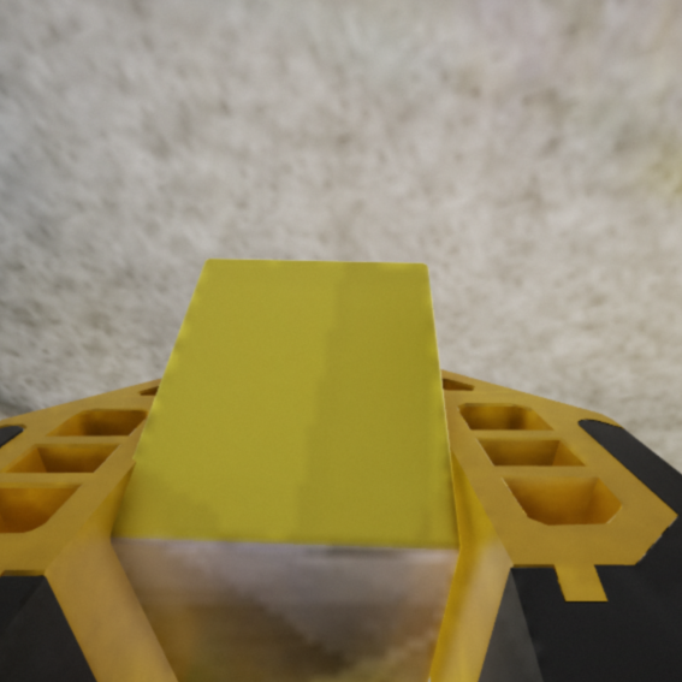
dist the spot at (x=54, y=416) to the spot at (x=309, y=270) in inches? No need to be exact. approx 2 in
distance camera the yellow long box seen at (x=276, y=398)
I need it in inches. No need to be exact. Maybe 3 in.
How far off is the spot at (x=156, y=553) from whoever took this picture in inches? No need to be exact. 3 in from the camera.
Where along the depth axis is the spot at (x=254, y=579), counting from the camera in inches? No need to be exact. It's 3 in away.
